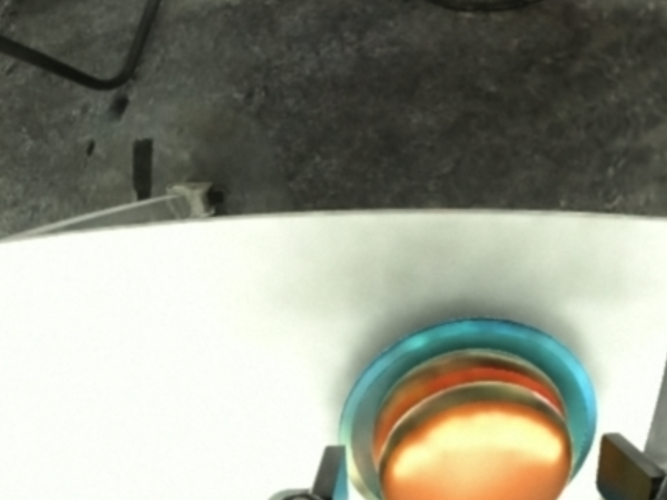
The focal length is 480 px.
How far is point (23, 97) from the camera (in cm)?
81.9
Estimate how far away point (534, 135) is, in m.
0.873
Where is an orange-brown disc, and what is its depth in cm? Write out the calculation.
Pixel: (473, 449)
Opposite edges: (382, 494), (569, 432)
Apparent size = sqrt((569 - 382)^2 + (494 - 432)^2) = 197 px
Physical size ≈ 6.2 cm
Depth = focal length * physical size / apparent size = 480 * 6.2 / 197 = 15.1 cm
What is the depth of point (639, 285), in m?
0.163
